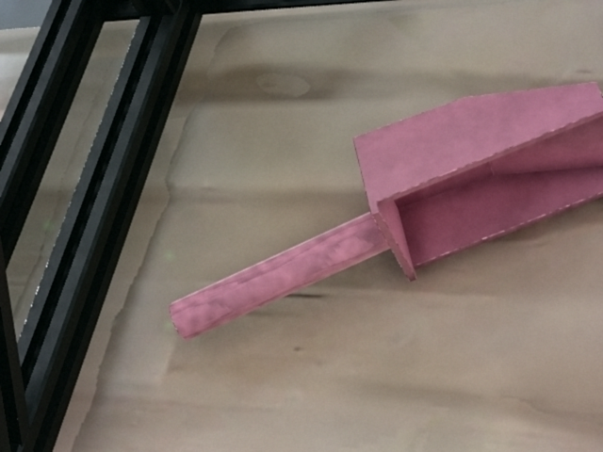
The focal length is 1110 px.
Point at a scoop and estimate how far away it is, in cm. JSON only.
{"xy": [418, 187], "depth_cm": 36.8}
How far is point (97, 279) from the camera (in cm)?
45.0
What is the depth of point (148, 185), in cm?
47.6
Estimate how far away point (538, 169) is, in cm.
40.5
